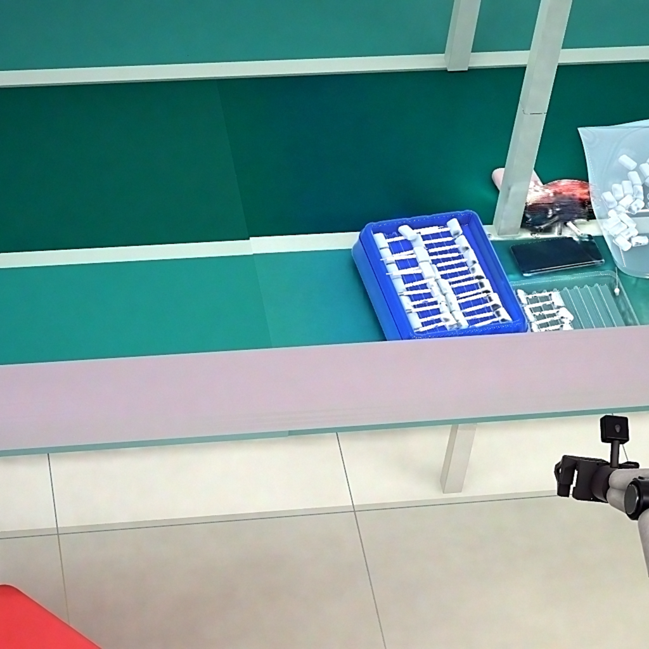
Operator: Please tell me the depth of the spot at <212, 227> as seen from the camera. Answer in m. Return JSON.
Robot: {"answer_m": 4.25}
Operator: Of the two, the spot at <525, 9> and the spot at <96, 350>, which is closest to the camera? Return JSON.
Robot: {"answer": "spot at <96, 350>"}
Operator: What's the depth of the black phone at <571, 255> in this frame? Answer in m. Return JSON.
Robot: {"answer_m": 4.27}
